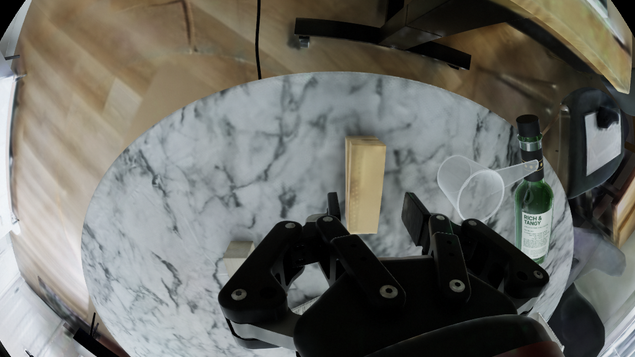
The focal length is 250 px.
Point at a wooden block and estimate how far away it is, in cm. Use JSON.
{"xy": [368, 156], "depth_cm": 17.2}
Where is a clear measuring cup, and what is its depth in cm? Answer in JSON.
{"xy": [469, 177], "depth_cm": 15.6}
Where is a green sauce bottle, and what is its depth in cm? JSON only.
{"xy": [534, 236], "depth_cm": 19.0}
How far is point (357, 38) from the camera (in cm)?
62.1
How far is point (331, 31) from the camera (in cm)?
61.3
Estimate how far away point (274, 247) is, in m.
0.102
